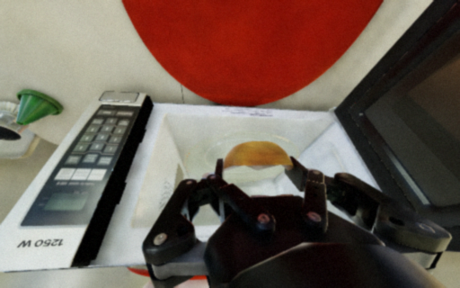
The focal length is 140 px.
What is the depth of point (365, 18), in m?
0.223
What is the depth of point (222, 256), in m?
0.061
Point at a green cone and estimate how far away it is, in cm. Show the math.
Location: (47, 105)
Opposite edges: (39, 91), (39, 119)
Size in the image = 119 − 91 = 28 px
True size ≈ 6.1 cm
Distance = focal length × true size / size in the image = 140 × 6.1 / 28 = 30.5 cm
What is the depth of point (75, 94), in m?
0.322
